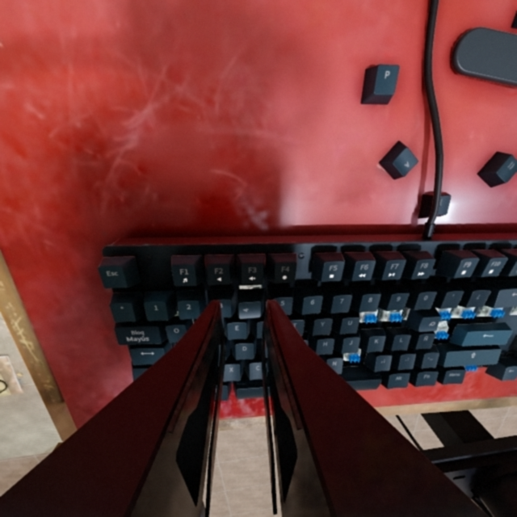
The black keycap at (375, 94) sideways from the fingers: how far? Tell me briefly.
Best guess: 79 mm to the right.
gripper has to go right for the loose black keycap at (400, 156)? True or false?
True.
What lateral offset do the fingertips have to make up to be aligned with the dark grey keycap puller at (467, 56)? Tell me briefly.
Around 133 mm to the right.
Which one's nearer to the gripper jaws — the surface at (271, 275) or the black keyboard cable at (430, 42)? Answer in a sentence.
That would be the surface at (271, 275).
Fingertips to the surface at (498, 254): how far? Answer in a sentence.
That's about 172 mm.
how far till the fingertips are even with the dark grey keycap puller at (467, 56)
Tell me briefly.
About 105 mm.
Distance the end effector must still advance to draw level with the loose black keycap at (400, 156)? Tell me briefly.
91 mm forward.
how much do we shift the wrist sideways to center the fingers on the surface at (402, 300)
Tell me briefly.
105 mm to the right, roughly.
